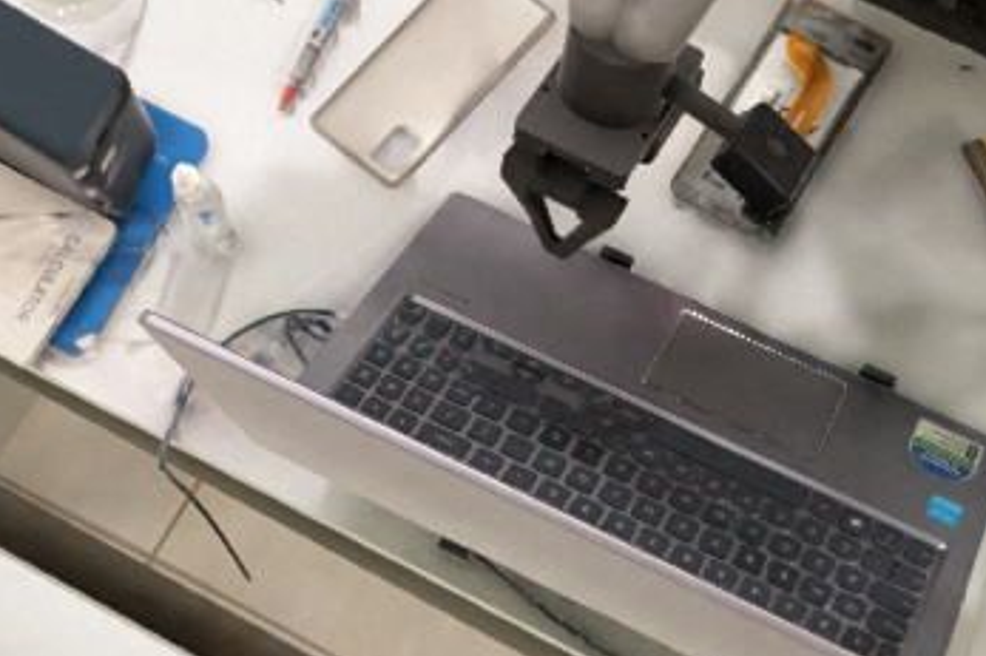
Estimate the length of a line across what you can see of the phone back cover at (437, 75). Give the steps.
Actual size ≈ 7.3 cm
Opposite edges: (392, 31), (473, 110)
Size in the image = √((473 - 392)² + (110 - 31)²) = 113 px
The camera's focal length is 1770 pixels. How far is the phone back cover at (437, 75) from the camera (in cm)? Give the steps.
Distance from the camera = focal length × actual size / size in the image = 1770 × 7.3 / 113 = 114.3 cm
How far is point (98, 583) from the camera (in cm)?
164.6
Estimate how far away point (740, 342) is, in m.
1.016
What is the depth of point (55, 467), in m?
1.770
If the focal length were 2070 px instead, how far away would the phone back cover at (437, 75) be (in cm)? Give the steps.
Distance from the camera = focal length × actual size / size in the image = 2070 × 7.3 / 113 = 133.7 cm
